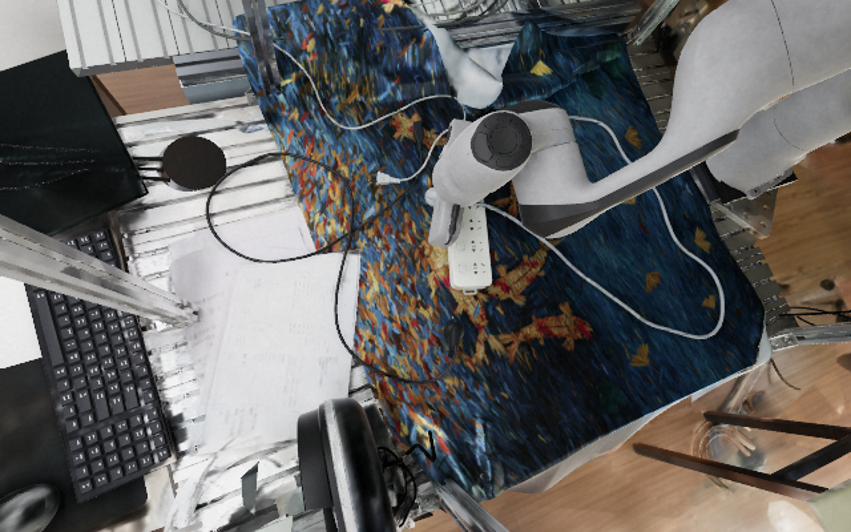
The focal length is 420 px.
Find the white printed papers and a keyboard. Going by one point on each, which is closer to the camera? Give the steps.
White printed papers: at (259, 334), depth ≈ 67.0 cm
Keyboard: at (92, 398), depth ≈ 60.7 cm
Depths: 60.7 < 67.0
Closer to the camera: keyboard
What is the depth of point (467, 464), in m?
0.68
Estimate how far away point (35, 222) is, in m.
0.64
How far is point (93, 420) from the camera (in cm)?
59.7
